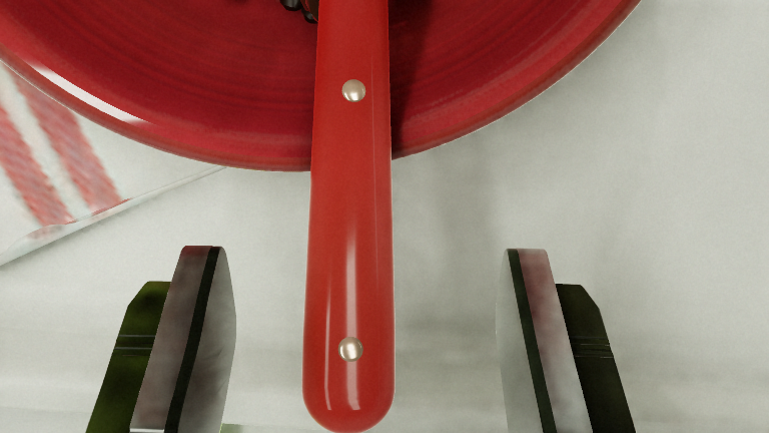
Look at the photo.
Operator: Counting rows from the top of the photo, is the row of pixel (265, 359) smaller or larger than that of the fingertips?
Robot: larger
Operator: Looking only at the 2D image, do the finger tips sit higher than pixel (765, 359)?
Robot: yes
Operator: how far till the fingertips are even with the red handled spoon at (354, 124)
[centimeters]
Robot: 3.0
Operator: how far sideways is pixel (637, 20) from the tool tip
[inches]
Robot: right: 2.8
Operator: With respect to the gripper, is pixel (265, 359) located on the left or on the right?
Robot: left
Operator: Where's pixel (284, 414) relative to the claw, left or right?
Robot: left
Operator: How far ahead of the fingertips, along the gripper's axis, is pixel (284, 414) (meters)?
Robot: 0.038
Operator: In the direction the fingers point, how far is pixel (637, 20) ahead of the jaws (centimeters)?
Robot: 9.8
